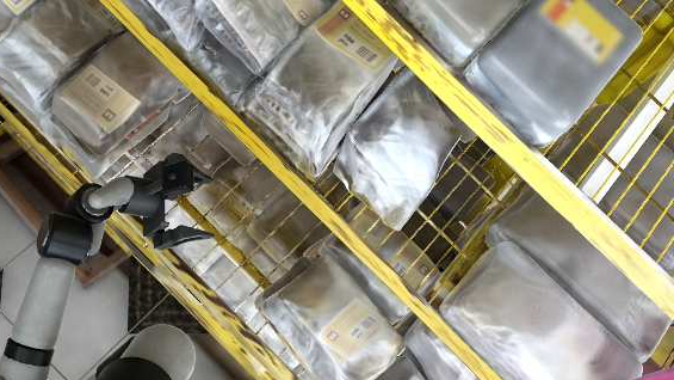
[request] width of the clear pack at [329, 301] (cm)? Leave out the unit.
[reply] 18.8
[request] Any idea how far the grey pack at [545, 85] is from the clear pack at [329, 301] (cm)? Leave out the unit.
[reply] 49.5
